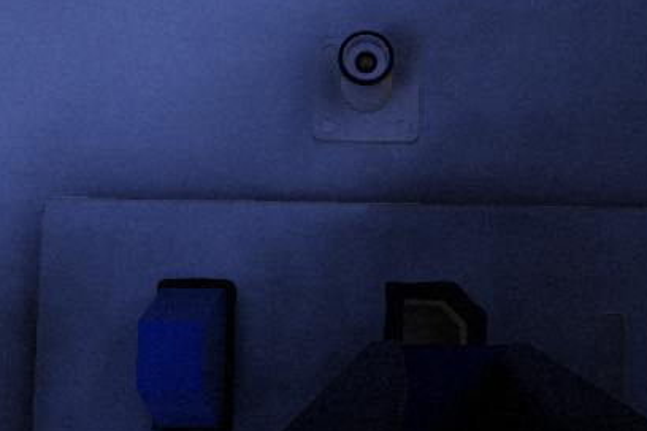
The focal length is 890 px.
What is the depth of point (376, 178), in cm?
14.8
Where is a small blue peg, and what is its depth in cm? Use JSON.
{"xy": [192, 376], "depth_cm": 12.1}
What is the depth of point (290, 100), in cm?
14.9
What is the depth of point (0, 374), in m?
0.15
